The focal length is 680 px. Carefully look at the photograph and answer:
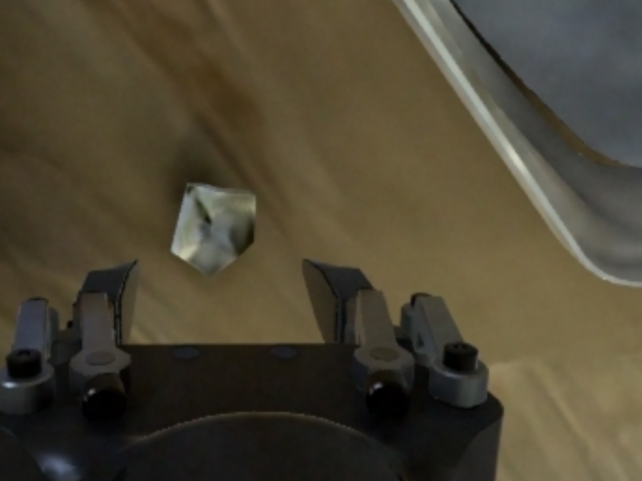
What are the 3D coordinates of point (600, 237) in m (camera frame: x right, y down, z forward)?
(0.104, -0.002, 0.277)

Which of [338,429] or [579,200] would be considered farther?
[579,200]

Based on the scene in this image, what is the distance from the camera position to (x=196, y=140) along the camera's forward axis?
0.287m

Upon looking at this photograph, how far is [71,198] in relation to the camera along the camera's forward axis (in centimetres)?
28.8

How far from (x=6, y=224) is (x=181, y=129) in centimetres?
9.0

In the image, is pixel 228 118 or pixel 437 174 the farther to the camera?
pixel 437 174

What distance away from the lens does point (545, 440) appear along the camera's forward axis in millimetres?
385

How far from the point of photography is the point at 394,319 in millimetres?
340

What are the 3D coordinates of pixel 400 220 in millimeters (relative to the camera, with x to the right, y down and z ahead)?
(35, -9, 319)

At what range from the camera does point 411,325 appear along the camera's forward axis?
0.168 meters

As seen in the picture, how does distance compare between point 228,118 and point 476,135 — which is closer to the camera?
point 228,118

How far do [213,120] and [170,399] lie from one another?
0.183m

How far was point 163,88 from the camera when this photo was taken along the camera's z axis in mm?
276

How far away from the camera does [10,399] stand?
0.363ft

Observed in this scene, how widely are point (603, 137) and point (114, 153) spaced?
19.5 centimetres

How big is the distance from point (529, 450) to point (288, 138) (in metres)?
0.217

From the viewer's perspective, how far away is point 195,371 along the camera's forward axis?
0.132 m

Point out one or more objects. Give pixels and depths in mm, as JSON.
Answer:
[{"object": "small rubbish scrap", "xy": [219, 228], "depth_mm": 277}]
